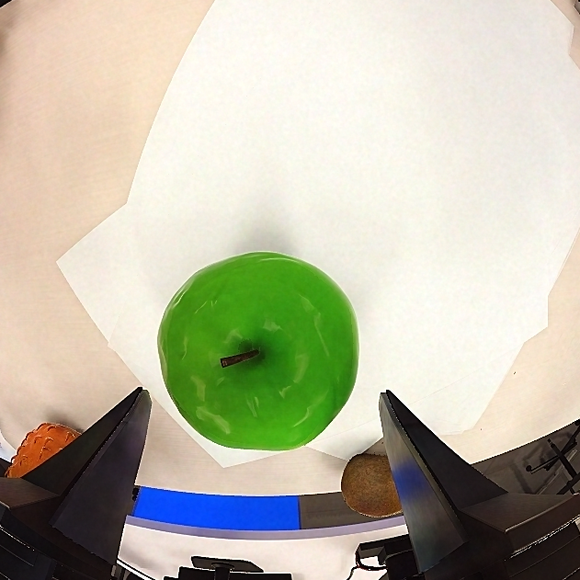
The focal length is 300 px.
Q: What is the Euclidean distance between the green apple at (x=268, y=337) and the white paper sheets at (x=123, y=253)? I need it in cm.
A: around 10.6 centimeters
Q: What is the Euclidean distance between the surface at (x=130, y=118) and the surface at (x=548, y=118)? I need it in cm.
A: around 24.9 centimeters
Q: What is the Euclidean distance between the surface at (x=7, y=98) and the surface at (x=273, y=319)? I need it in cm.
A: around 22.1 centimeters
